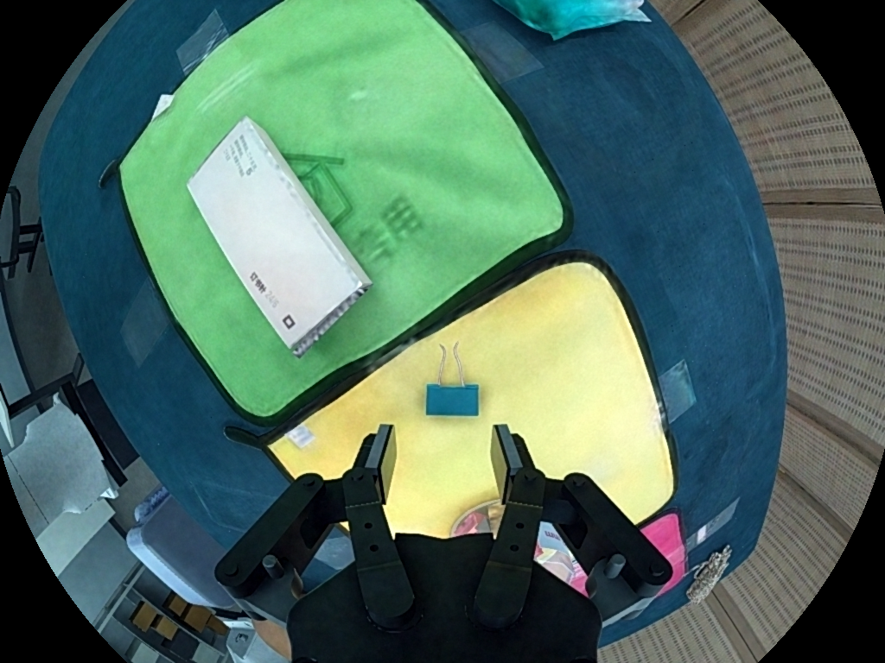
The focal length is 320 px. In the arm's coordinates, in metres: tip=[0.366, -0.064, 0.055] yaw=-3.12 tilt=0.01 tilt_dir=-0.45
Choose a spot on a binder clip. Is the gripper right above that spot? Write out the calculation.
Binder clip: pixel (448, 399)
Going straight down, the gripper lands at: (443, 407)
Offset right in the picture ≈ 0.003 m
Offset up in the picture ≈ 0.004 m
Picture right, in the arm's axes = (cos(yaw), sin(yaw)) = (cos(-3.12), sin(-3.12)) = (-1.000, -0.022)
Picture up, in the arm's axes = (-sin(yaw), cos(yaw)) = (0.022, -1.000)
Move = offset right × picture right + offset up × picture up = 0.003 × (-1.000, -0.022) + 0.004 × (0.022, -1.000) = (-0.003, -0.004) m
Goal = tip + move = (0.366, -0.064) + (-0.003, -0.004) = (0.363, -0.068) m
Length of the move = √((-0.003)² + (-0.004)²) = 0.005 m
Lined up (within 0.02 m)? 0.005 < 0.02, so yes
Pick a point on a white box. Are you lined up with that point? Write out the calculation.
White box: pixel (265, 211)
Going straight down, the gripper lands at: (443, 407)
Offset right in the picture ≈ -0.095 m
Offset up in the picture ≈ 0.119 m
Picture right, in the arm's axes = (cos(yaw), sin(yaw)) = (cos(-3.12), sin(-3.12)) = (-1.000, -0.022)
Picture up, in the arm's axes = (-sin(yaw), cos(yaw)) = (0.022, -1.000)
Move = offset right × picture right + offset up × picture up = -0.095 × (-1.000, -0.022) + 0.119 × (0.022, -1.000) = (0.098, -0.117) m
Goal = tip + move = (0.366, -0.064) + (0.098, -0.117) = (0.464, -0.181) m
Length of the move = √(0.098² + (-0.117)²) = 0.153 m
Lined up (within 0.02 m)? 0.153 ≥ 0.02, so no
